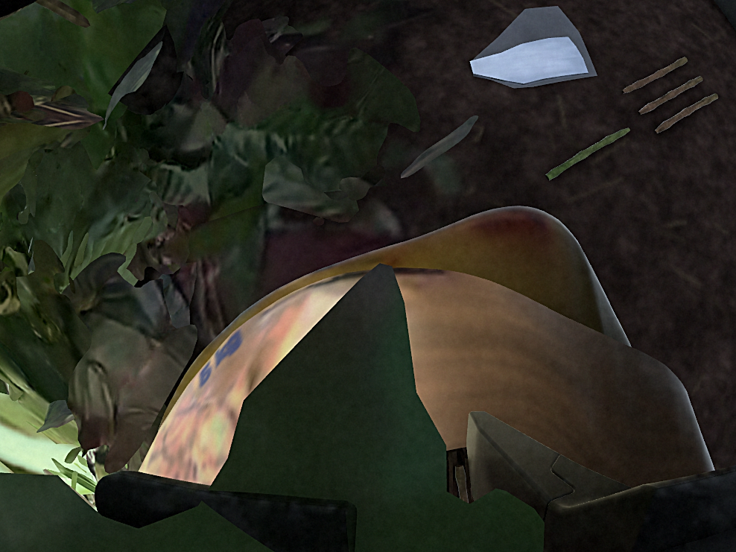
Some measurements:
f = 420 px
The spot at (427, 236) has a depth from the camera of 254mm.
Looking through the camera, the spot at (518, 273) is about 205mm away.
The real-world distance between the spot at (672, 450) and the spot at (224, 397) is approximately 193mm.
